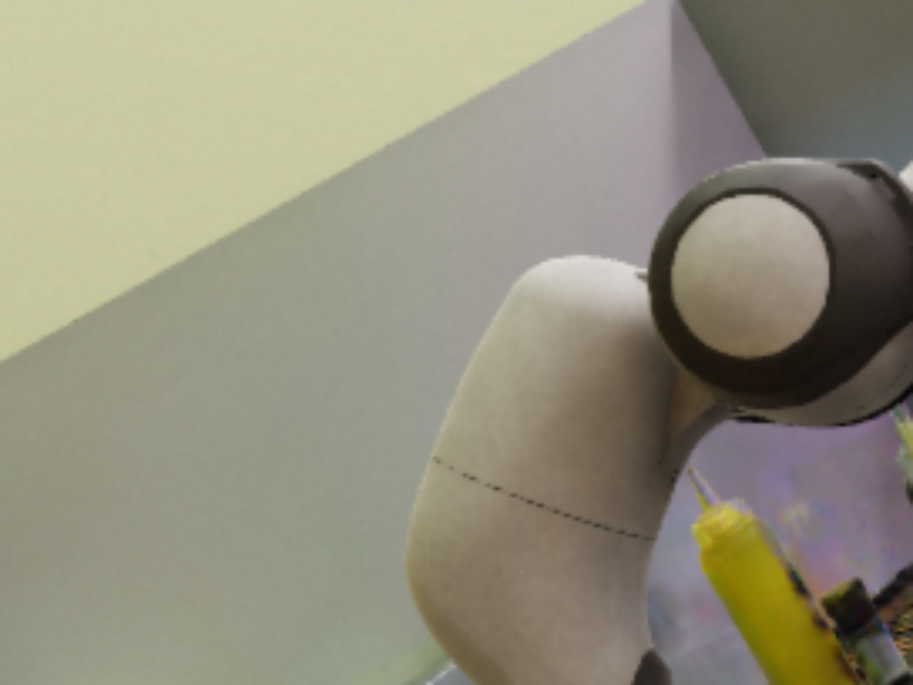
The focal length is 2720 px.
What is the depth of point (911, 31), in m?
2.276
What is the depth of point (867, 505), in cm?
245.5
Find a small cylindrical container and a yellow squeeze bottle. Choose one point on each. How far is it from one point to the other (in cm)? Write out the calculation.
Small cylindrical container: at (871, 643), depth ≈ 205.9 cm
Yellow squeeze bottle: at (817, 673), depth ≈ 210.4 cm
Offset in the image plane ≈ 4.5 cm
Depth offset = 210.4 - 205.9 = 4.5 cm
Distance = √(offset in the image plane² + depth offset²) = √(4.5² + 4.5²) = 6.4 cm
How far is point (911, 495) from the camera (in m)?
2.092
